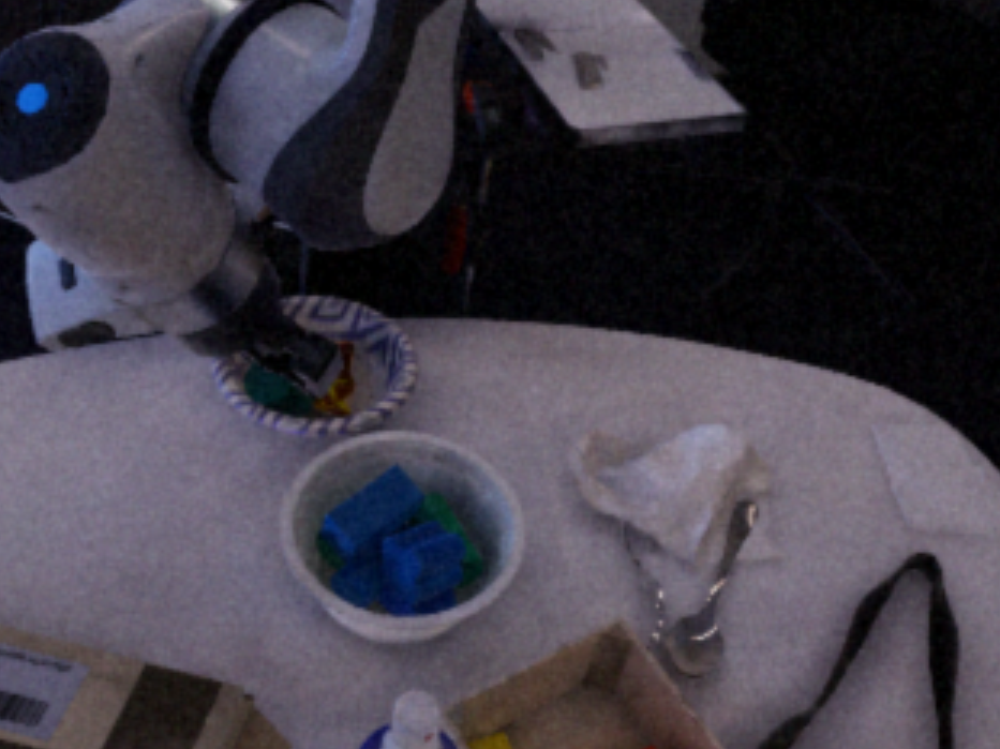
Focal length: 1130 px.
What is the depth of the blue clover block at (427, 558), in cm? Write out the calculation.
Actual span ≈ 5.6 cm
Opposite edges: (380, 580), (462, 543)
Span in pixels = √((462 − 380)² + (580 − 543)²) = 90 px
Distance from the camera = focal length × actual span ÷ span in pixels = 1130 × 5.6 ÷ 90 = 70.3 cm
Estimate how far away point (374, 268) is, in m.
1.064
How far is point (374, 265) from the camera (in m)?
1.061
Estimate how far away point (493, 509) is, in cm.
75.8
